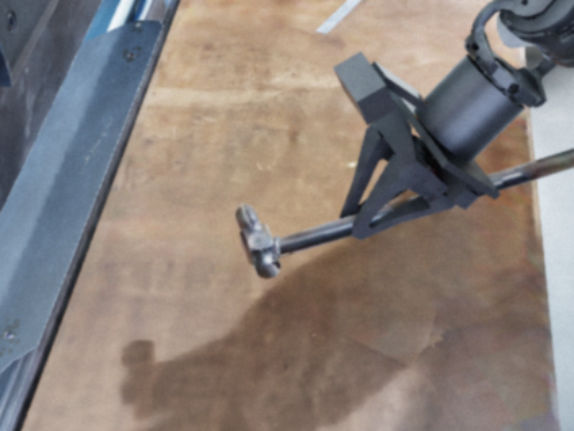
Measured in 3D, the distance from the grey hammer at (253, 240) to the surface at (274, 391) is 118 mm.
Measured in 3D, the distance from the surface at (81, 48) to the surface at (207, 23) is 173 mm.
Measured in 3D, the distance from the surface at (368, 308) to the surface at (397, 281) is 39 mm.
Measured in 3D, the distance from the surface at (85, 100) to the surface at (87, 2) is 97 mm.
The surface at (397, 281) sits 810 mm from the camera.
